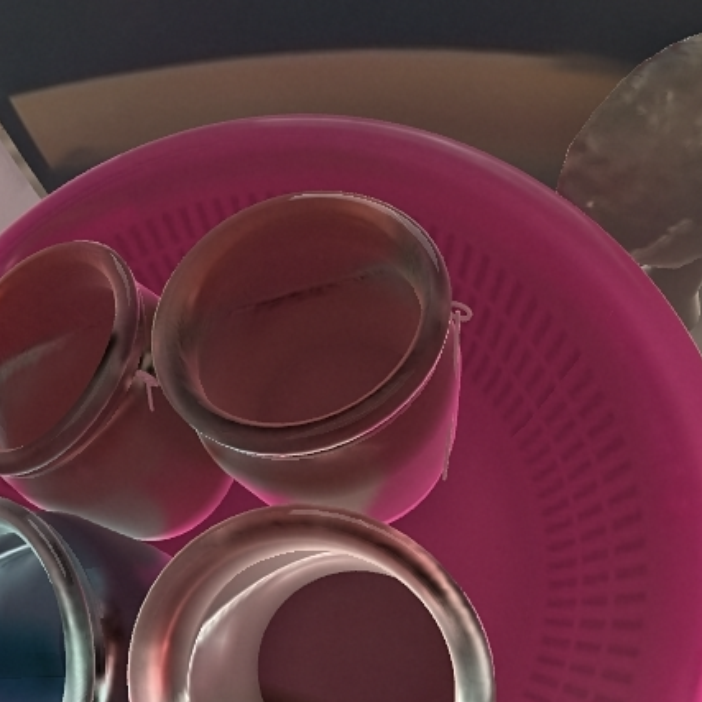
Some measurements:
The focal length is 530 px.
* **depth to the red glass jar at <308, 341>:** 21.7 cm
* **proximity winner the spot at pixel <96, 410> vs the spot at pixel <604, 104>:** The spot at pixel <96, 410>
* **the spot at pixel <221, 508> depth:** 20.6 cm
